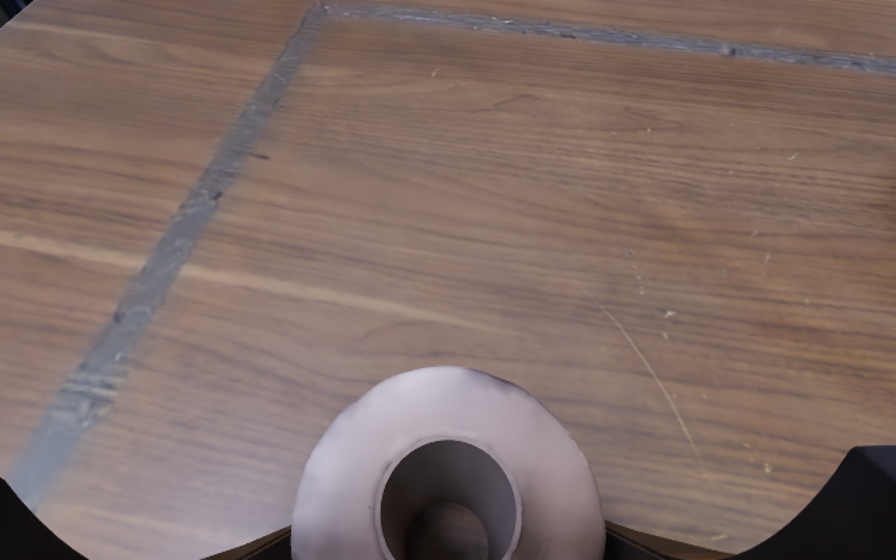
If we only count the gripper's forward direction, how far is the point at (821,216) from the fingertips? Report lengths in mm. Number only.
152
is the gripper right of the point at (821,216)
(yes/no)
No
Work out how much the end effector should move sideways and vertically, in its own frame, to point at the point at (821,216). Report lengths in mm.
right 209 and up 44
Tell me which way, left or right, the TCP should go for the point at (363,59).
left
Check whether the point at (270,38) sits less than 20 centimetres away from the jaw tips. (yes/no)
No
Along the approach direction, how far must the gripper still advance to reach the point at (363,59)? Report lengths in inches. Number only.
10.8
